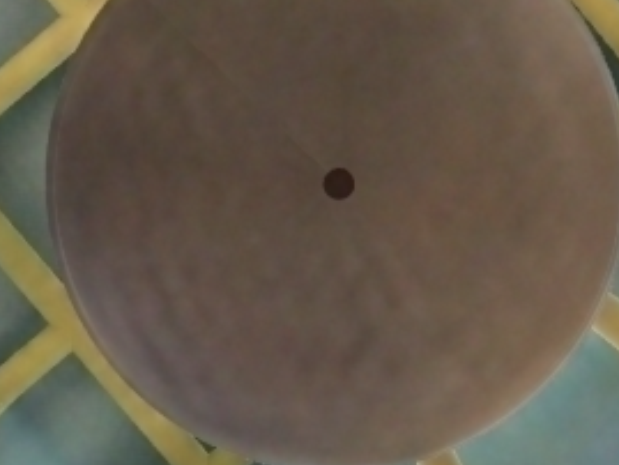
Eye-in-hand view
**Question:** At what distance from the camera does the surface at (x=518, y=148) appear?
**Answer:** 10.2cm

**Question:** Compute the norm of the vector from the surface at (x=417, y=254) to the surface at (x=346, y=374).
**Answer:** 1.1cm

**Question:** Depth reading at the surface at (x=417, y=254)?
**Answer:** 10.3cm

